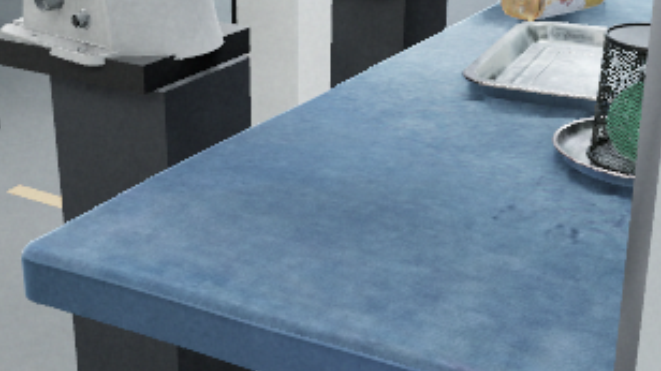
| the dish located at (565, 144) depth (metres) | 0.802 |
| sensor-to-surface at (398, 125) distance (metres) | 0.856 |
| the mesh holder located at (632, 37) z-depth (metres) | 0.746 |
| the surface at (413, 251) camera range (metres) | 0.637 |
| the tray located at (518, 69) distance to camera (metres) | 1.010 |
